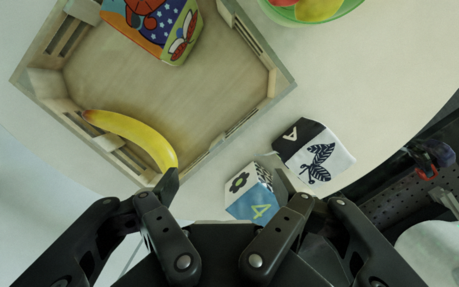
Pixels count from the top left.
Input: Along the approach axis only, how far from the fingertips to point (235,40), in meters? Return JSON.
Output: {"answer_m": 0.151}
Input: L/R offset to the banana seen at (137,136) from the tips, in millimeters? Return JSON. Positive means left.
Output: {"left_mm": 148}
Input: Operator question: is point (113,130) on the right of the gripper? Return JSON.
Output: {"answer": false}
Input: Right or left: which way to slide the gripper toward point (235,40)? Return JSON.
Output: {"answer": "right"}
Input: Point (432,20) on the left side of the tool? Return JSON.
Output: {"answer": false}
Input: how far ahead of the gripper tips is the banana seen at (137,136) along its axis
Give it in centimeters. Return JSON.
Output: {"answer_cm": 11.4}
